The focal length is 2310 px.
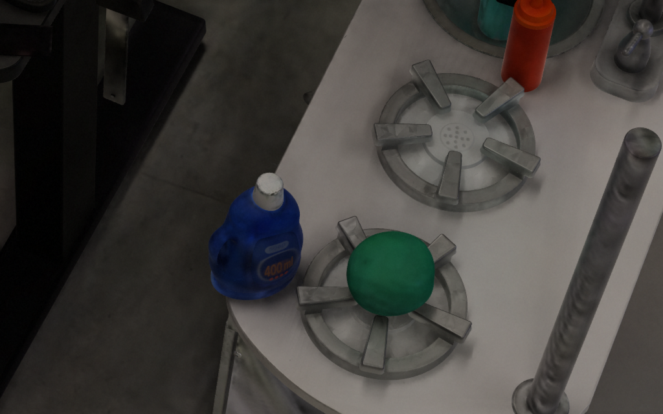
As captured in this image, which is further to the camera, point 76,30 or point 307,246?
point 76,30

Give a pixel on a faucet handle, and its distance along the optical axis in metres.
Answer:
[631,48], 1.896 metres

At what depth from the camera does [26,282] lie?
226.2 centimetres

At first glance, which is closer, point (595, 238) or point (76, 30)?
point (595, 238)

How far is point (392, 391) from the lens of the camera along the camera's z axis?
5.792 ft

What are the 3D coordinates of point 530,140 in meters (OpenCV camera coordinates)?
(0.163, -0.054, 1.895)

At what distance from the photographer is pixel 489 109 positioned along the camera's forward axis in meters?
1.891

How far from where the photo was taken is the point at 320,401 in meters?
1.754

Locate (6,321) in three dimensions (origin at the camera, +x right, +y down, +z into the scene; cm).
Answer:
(-31.4, 11.1, 223.5)

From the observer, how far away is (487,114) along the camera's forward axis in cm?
188.8

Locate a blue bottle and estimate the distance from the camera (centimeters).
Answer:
(269,262), 175.3 centimeters

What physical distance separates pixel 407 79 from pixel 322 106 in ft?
0.261

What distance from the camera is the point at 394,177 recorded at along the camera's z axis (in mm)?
1866

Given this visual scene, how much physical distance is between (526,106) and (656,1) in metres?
0.142

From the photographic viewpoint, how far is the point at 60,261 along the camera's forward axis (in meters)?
2.272

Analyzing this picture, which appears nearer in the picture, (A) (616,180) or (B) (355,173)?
(A) (616,180)

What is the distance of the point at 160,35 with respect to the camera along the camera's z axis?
8.017ft

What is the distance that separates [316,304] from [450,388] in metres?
0.122

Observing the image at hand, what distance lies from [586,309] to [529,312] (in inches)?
7.50
